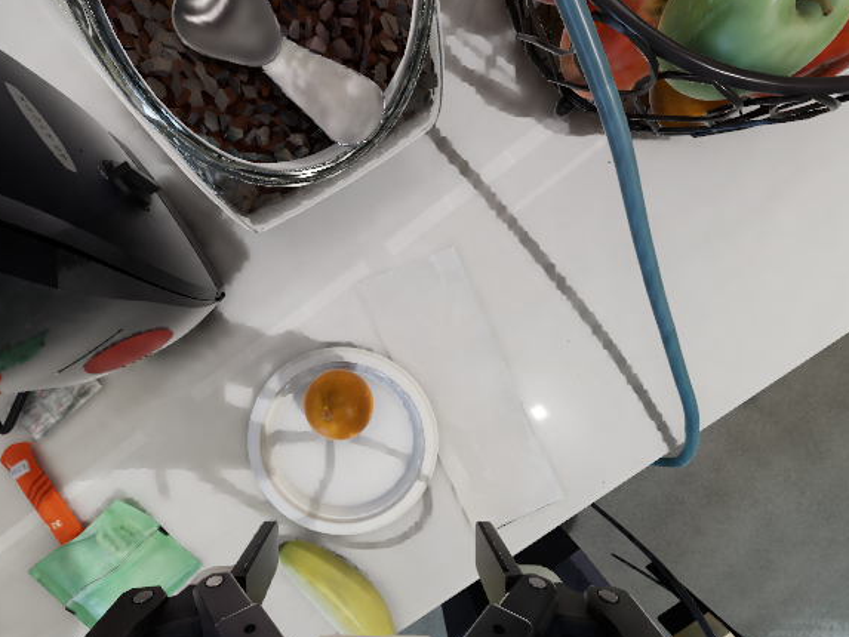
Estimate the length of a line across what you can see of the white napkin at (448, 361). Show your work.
Real size ≈ 22.9 cm
Endpoints: (405, 265), (518, 518)
Apparent size = sqrt((518 - 405)^2 + (518 - 265)^2) = 277 px
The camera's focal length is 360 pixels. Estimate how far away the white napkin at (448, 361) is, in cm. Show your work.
Distance = focal length * real size / apparent size = 360 * 22.9 / 277 = 29.8 cm
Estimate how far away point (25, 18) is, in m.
0.265
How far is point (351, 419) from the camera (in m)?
0.248
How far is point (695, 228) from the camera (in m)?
0.277
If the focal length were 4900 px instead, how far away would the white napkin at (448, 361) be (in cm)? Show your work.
Distance = focal length * real size / apparent size = 4900 * 22.9 / 277 = 405.1 cm
